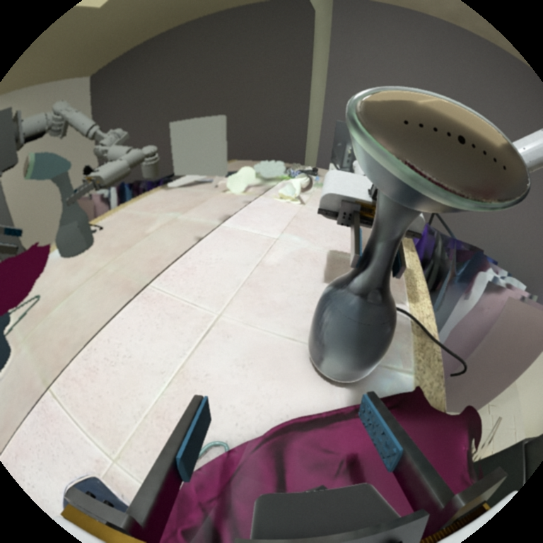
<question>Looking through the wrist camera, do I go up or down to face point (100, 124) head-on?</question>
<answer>up</answer>
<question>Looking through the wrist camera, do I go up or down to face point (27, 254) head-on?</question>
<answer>up</answer>
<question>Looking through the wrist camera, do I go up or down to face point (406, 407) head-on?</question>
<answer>down</answer>
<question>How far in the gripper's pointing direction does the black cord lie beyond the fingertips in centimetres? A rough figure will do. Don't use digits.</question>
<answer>twenty-three centimetres</answer>
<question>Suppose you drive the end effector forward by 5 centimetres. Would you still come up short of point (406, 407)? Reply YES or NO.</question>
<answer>YES</answer>
